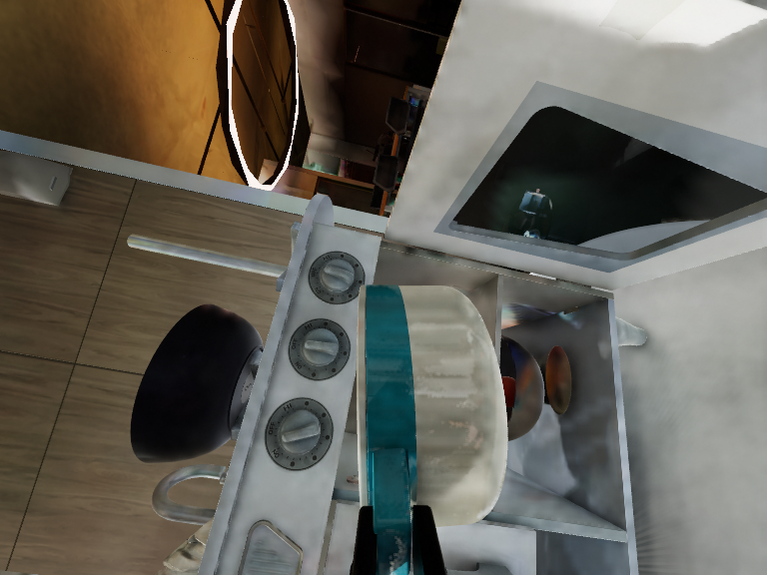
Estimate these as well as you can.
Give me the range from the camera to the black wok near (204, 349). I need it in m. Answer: The estimated depth of the black wok from the camera is 0.278 m.
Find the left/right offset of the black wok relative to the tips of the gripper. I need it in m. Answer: The horizontal offset in the image from the tool tip to the black wok is 0.176 m left.
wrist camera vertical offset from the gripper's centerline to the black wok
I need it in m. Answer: Relative to where the jaws point in the wrist view, the black wok is 0.025 m up.
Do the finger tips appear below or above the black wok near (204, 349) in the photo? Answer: The finger tips appear below the black wok near (204, 349) in the photo.
